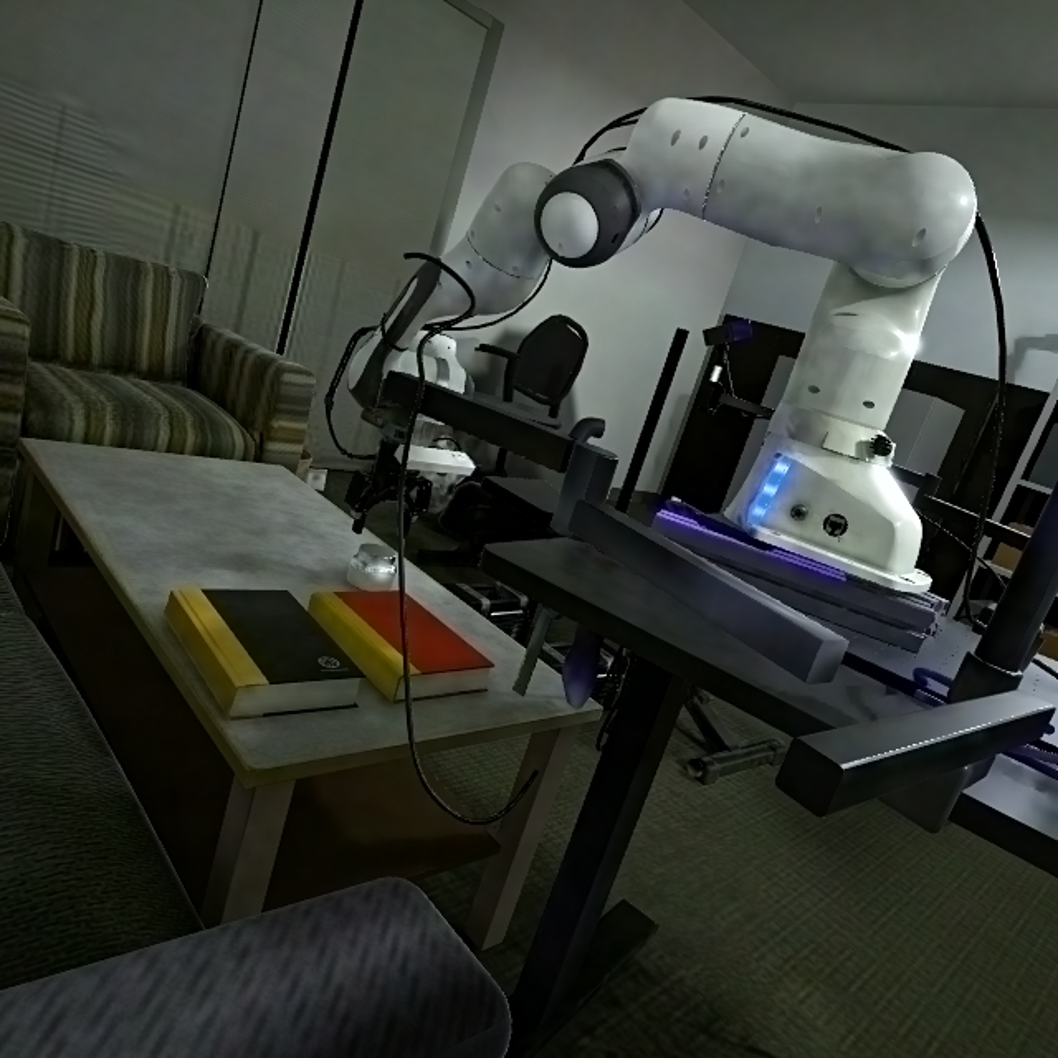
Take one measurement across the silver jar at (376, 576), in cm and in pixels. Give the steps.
True size: about 7.7 cm
Edge pixels: (349, 569), (393, 581)
Size in the image = sqrt((393 - 349)^2 + (581 - 569)^2) = 46 px
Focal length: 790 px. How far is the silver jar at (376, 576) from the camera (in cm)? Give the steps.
Depth = focal length * true size / size in the image = 790 * 7.7 / 46 = 132.2 cm
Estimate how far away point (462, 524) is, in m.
3.341
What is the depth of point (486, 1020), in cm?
38.4
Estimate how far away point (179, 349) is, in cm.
245.7
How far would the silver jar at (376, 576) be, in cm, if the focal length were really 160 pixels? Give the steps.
Depth = focal length * true size / size in the image = 160 * 7.7 / 46 = 26.8 cm
